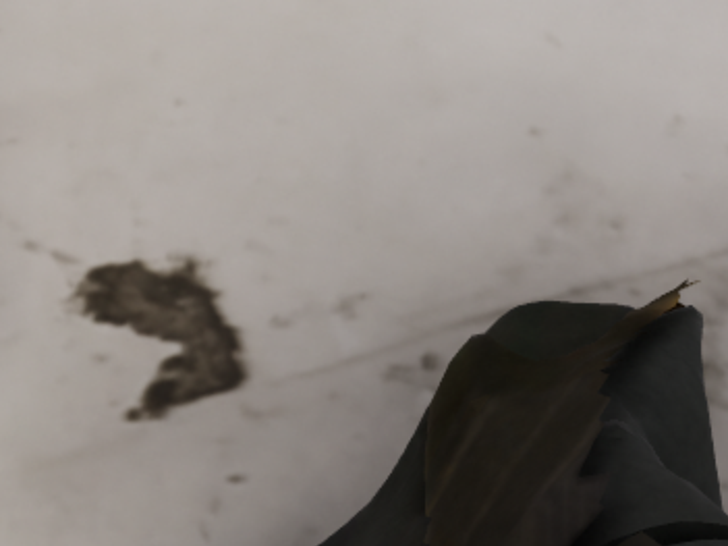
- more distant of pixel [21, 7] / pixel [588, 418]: Pixel [21, 7]
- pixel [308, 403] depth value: 29 cm
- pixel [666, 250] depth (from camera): 29 cm
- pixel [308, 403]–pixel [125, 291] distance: 4 cm
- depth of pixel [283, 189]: 30 cm
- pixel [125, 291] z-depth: 30 cm
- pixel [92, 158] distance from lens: 30 cm
